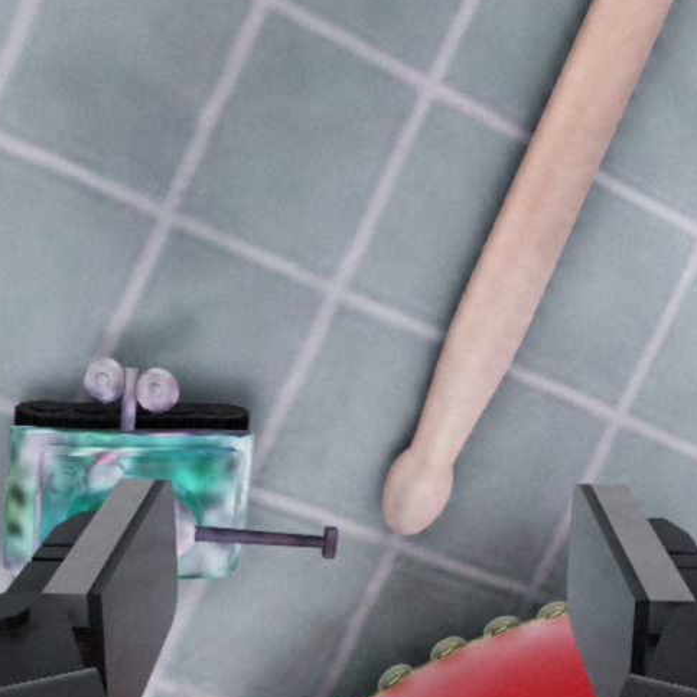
Euclidean the spot at pixel (230, 97)–the wooden drumstick at pixel (439, 433) (metres)	0.08
the spot at pixel (507, 601) distance to camera (metres)	0.25
the wooden drumstick at pixel (439, 433) distance to camera (metres)	0.22
depth of the spot at pixel (230, 97) (metres)	0.21
